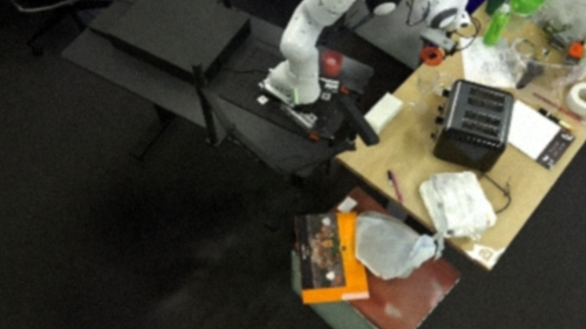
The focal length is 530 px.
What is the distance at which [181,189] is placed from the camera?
9.398 feet

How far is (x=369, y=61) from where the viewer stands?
333.2cm

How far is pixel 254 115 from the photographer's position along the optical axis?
217.1cm

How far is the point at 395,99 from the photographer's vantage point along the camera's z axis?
2.179 meters

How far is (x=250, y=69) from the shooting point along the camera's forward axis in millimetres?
2190

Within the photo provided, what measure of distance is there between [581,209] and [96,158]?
8.670 feet

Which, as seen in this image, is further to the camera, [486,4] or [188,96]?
[486,4]

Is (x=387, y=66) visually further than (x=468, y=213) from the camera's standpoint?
Yes

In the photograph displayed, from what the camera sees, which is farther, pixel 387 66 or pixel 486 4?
pixel 387 66

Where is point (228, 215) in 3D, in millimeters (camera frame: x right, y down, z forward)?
(-336, 269, 2789)

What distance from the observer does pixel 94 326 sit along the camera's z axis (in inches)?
98.16

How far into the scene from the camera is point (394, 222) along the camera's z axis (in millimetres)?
2061

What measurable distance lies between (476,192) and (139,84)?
141.5 cm

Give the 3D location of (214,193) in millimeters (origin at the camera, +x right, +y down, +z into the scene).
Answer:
(-416, 158, 2853)

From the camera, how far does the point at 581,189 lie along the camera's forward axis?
2885 mm

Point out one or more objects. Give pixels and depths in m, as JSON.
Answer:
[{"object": "white plastic bag", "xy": [470, 220], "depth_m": 1.859}, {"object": "orange black package", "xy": [331, 239], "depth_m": 2.077}]

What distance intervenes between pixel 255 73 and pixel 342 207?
66.9 cm

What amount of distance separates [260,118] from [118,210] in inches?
42.86
